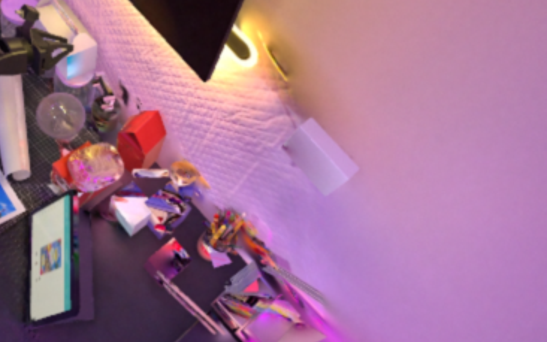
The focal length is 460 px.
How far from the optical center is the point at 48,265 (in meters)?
0.971

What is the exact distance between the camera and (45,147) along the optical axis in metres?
1.147

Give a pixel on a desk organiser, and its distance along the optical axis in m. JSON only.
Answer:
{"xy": [226, 303], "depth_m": 1.089}

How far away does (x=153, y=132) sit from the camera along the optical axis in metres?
1.080

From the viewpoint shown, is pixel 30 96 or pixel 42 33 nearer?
pixel 42 33

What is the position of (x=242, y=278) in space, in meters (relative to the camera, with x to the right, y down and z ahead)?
(-0.076, 0.256, 1.114)

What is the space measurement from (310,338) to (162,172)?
1.699 feet

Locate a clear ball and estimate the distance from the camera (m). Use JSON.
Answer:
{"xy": [63, 112], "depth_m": 1.091}

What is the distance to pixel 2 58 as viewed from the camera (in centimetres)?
87.5

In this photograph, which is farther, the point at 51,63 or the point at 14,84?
the point at 14,84

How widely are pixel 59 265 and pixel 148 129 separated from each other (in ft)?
1.162

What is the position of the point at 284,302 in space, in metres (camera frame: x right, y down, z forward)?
(0.023, 0.307, 1.104)

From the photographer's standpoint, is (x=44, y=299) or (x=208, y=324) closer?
(x=44, y=299)

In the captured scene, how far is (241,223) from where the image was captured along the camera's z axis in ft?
3.585

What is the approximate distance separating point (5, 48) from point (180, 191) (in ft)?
1.623

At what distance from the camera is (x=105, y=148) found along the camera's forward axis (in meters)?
1.079

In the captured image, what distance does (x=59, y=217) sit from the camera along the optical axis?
0.982 meters

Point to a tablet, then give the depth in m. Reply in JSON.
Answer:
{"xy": [48, 263], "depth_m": 0.972}

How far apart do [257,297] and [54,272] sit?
46.3 centimetres

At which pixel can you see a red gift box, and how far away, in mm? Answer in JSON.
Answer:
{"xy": [60, 179], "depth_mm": 1061}

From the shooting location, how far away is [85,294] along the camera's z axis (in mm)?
1038
